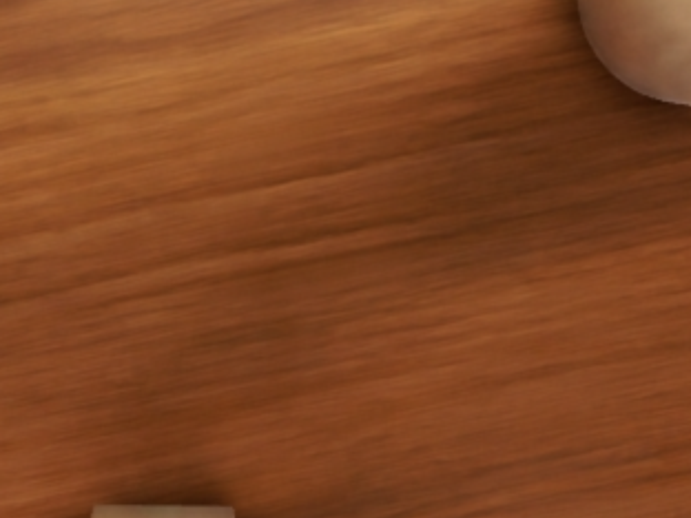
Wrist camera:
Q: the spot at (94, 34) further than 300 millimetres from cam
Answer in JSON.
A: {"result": false}
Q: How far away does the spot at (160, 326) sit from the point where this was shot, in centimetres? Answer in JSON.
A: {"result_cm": 15.7}
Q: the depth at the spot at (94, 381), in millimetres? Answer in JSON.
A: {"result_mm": 157}
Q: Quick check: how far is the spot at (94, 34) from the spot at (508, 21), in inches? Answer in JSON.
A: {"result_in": 3.1}
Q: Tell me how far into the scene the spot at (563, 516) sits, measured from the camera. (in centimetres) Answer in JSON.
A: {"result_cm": 18.4}
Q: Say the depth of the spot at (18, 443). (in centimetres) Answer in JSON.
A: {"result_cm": 15.6}
